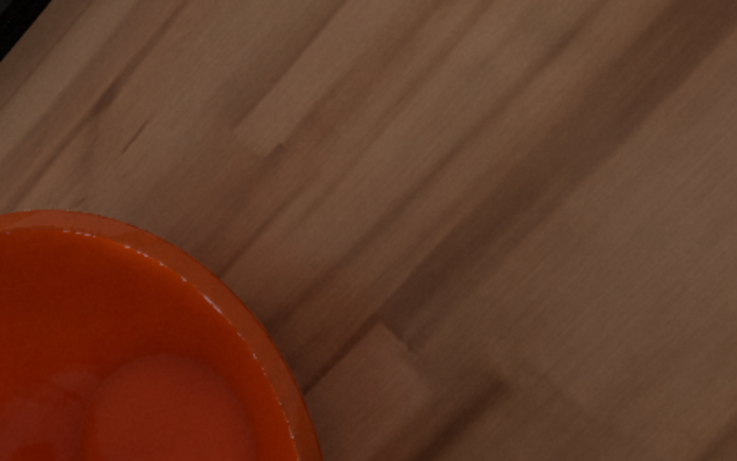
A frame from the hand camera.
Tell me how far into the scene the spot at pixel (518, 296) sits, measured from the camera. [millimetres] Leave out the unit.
280
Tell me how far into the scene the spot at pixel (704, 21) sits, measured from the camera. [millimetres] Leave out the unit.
275
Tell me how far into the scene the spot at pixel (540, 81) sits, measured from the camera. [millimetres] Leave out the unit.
286
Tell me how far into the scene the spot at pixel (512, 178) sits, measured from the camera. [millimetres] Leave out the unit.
285
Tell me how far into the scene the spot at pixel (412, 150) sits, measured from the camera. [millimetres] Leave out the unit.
295
